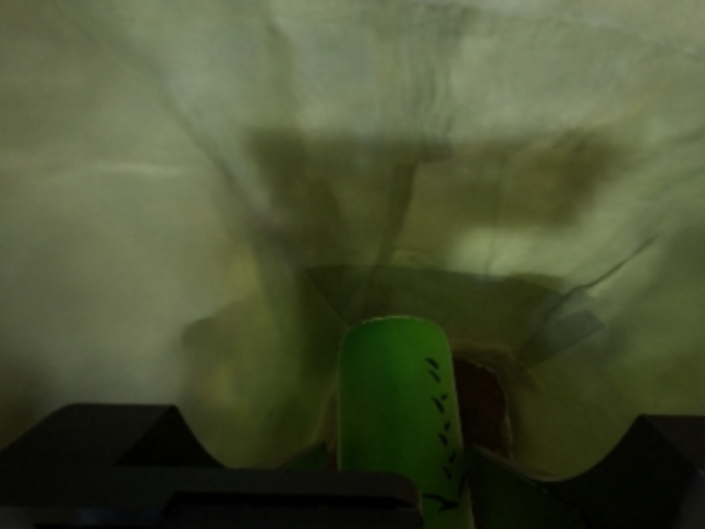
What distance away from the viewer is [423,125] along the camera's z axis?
76mm

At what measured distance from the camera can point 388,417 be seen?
12.6cm

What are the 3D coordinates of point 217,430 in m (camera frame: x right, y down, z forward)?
(-0.040, 0.051, 0.098)

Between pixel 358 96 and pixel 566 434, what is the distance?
0.173 metres

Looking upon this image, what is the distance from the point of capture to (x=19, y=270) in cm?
6.2

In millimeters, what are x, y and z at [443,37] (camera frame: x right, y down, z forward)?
(18, -43, 57)

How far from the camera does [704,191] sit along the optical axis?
0.229 ft

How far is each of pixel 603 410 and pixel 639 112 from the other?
0.117m

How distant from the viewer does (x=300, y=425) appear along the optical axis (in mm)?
148

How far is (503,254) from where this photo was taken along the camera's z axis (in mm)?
114

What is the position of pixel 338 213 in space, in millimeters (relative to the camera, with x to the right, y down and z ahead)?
(-3, -17, 106)

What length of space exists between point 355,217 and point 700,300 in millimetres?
111

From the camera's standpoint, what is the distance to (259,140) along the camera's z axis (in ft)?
0.258

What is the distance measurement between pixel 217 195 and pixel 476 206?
0.077 metres

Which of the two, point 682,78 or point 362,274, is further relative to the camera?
point 362,274

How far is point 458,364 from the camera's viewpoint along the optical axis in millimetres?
201

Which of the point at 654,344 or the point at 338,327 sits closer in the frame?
the point at 654,344

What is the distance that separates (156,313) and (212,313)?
0.014m

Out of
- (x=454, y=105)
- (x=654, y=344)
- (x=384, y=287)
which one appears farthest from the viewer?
(x=384, y=287)

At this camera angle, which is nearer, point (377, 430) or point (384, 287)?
point (377, 430)

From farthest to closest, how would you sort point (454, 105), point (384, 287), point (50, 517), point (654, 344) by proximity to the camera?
point (384, 287) → point (654, 344) → point (454, 105) → point (50, 517)

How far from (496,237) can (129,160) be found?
0.349ft

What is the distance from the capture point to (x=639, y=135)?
2.55 inches
